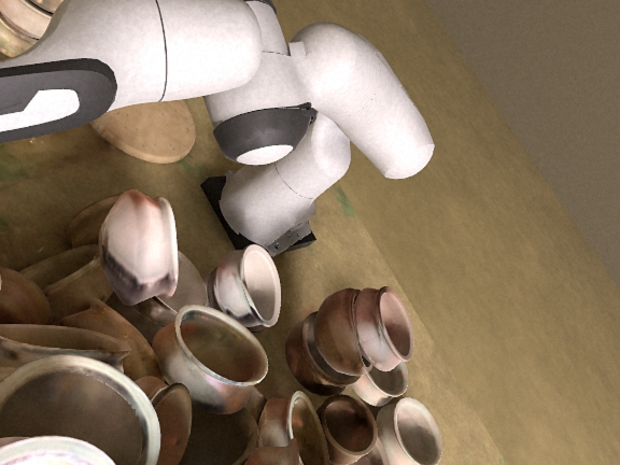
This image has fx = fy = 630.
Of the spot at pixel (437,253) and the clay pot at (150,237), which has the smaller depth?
clay pot at (150,237)
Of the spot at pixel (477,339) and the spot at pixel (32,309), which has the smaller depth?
spot at pixel (32,309)
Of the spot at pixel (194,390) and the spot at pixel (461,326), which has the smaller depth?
spot at pixel (194,390)
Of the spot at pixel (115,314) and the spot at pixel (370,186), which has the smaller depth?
spot at pixel (115,314)
